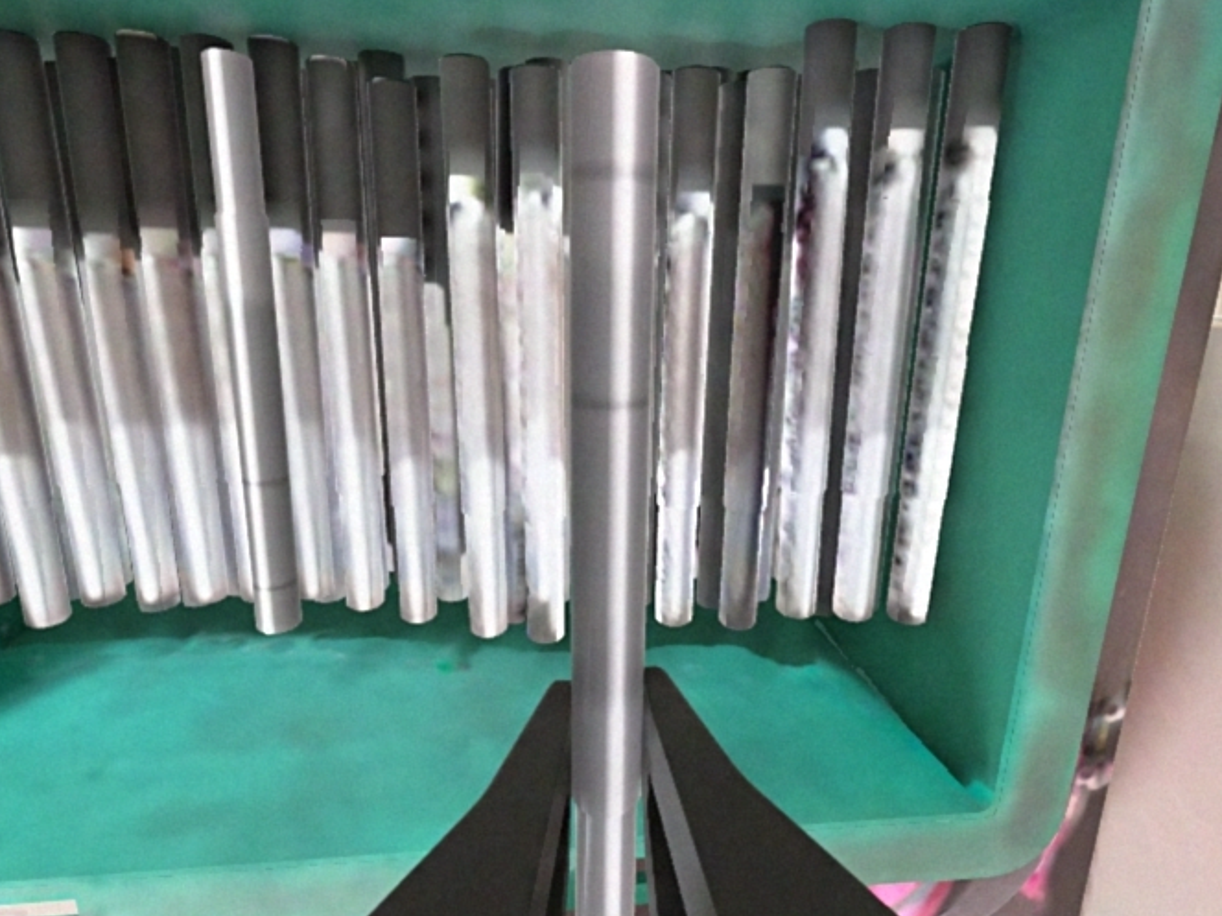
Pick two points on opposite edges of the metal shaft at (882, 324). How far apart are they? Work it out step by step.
Actual size ~ 13.7 cm
Edges: (855, 620), (910, 22)
Size in the image = sqrt((910 - 855)**2 + (620 - 22)**2) = 601 px
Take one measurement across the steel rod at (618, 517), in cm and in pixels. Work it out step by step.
Actual size ~ 1.1 cm
Edges: (569, 517), (648, 517)
Size in the image = 648 - 569 = 79 px
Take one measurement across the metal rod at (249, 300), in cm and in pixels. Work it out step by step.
Actual size ~ 13.7 cm
Edges: (224, 50), (282, 631)
Size in the image = sqrt((282 - 224)**2 + (631 - 50)**2) = 584 px
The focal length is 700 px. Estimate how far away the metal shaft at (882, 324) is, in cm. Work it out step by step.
Depth = focal length * actual size / size in the image = 700 * 13.7 / 601 = 16.0 cm
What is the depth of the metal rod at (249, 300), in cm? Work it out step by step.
Depth = focal length * actual size / size in the image = 700 * 13.7 / 584 = 16.4 cm
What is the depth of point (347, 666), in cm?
21.5
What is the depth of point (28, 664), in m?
0.214
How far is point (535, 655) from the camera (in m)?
0.222
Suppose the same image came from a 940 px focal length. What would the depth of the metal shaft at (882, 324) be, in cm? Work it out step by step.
Depth = focal length * actual size / size in the image = 940 * 13.7 / 601 = 21.4 cm
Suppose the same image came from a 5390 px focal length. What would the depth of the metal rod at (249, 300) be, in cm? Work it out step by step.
Depth = focal length * actual size / size in the image = 5390 * 13.7 / 584 = 126.4 cm
